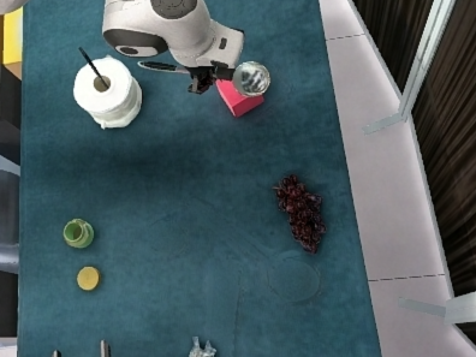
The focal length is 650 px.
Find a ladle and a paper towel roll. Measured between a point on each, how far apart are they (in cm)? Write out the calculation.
Ladle: at (245, 79), depth ≈ 130.4 cm
Paper towel roll: at (95, 96), depth ≈ 141.1 cm
Offset in the image plane ≈ 31.5 cm
Depth offset = 141.1 - 130.4 = 10.7 cm
Distance = sqrt(offset in the image plane^2 + depth offset^2) = sqrt(31.5^2 + 10.7^2) = 33.3 cm
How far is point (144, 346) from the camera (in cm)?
131.2
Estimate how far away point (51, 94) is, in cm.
154.9
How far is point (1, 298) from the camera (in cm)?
143.1
